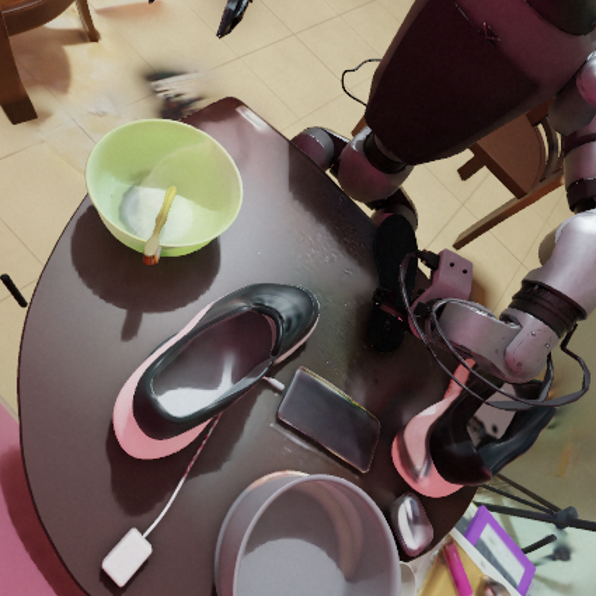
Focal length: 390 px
Q: Work out how far the black sneaker located at (x=225, y=337) is from the camera's viewpoint.
A: ~48.5 cm
Q: Tell me the distance between the camera and the pot located at (x=302, y=565).
A: ~46.7 cm
Q: In this photo, does the green bowl located at (x=147, y=157) lie less than 41 cm from the point the shot was taken from?
A: nope
Q: Depth comparison between point (x=170, y=372) and point (x=436, y=146): which is farther?
A: point (x=436, y=146)
Q: Estimate the distance that separates the black sneaker located at (x=225, y=337) and the pot located at (x=302, y=565).
A: ~27.7 cm
